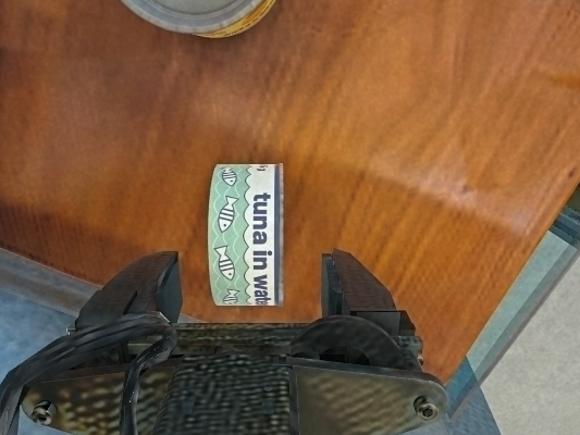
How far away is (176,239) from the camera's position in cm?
24.1

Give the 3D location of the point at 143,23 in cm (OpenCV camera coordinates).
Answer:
(-6.7, -8.9, 20.4)

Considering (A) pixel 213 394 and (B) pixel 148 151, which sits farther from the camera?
(B) pixel 148 151

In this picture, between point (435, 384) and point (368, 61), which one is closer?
point (435, 384)

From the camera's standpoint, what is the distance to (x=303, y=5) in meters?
0.203

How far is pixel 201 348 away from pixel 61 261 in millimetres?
161

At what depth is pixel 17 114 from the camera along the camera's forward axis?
0.711 feet

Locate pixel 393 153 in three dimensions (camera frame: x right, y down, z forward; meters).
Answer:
(0.052, -0.032, 0.227)

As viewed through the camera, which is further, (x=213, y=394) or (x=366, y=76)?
(x=366, y=76)

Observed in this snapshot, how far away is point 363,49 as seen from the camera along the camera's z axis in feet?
0.690

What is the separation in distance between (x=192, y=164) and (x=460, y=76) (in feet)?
0.453

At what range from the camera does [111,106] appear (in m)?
0.216

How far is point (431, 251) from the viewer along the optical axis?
247 mm

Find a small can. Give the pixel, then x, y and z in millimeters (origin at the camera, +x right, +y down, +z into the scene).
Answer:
(254, 256), at (-14, 15, 174)

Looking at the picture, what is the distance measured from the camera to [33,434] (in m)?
0.220

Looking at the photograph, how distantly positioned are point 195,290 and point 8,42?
15.3 cm

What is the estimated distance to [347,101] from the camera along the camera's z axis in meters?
0.218

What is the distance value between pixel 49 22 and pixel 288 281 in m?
0.173
